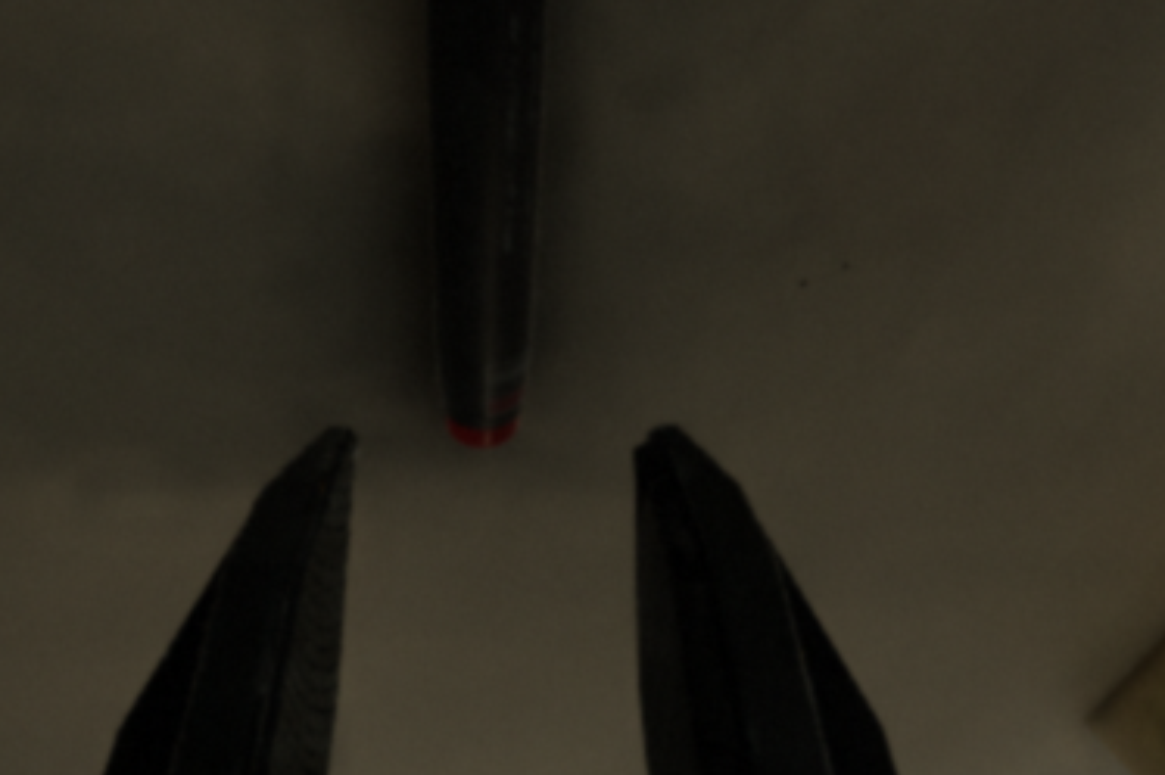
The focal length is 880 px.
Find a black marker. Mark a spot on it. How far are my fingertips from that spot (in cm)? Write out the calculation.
Where the fingertips would meet: at (495, 451), depth ≈ 11.5 cm
Black marker: at (503, 94), depth ≈ 12.9 cm
Ahead = object depth - fingertip depth = 12.9 - 11.5 = 1.4 cm
Right of the fingertips ≈ 0.1 cm
Down from the fingertips ≈ -4.9 cm
Straight-line distance = √(ahead² + right² + down²) = √(1.4² + 0.1² + (-4.9)²) = 5.1 cm
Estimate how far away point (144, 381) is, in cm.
15.4
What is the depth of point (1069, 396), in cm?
27.7
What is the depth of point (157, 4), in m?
0.12
